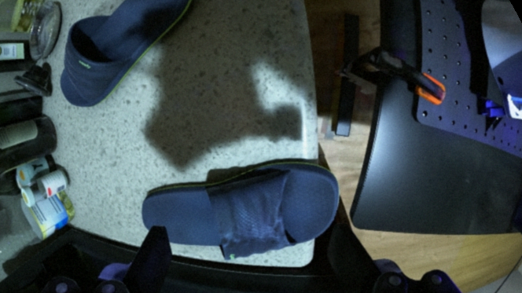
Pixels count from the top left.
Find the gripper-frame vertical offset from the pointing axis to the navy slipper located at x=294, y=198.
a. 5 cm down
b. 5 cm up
a.
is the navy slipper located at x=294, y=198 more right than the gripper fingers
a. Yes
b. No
a.
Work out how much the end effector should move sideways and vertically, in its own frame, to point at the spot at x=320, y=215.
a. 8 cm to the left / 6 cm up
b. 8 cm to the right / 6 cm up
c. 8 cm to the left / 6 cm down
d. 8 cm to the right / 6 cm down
d.
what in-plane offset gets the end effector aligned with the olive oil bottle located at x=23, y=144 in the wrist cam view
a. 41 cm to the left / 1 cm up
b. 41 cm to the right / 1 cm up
a.
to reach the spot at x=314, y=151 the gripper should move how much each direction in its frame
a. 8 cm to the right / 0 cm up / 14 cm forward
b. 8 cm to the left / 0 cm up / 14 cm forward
a.
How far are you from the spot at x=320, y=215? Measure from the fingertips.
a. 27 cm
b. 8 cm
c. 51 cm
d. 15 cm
d.
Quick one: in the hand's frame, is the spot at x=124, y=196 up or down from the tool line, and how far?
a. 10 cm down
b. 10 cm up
a.
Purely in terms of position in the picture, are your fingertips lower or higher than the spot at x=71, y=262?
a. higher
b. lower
a.
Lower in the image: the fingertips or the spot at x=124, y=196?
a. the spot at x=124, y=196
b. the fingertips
b.
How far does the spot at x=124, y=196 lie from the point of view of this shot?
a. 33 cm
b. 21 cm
a.
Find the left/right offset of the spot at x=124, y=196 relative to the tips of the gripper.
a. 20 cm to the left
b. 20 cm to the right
a.
